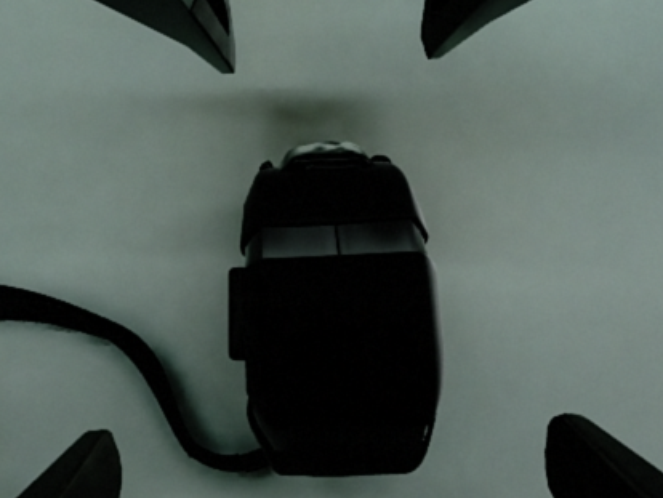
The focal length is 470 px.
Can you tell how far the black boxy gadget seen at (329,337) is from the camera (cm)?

9.5 centimetres

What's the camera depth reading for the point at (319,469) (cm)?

11.1 centimetres

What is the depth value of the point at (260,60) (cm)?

20.7 centimetres

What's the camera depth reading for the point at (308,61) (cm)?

20.9 centimetres

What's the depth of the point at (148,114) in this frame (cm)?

19.6 centimetres

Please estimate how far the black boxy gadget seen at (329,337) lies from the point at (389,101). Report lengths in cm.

13.9 centimetres

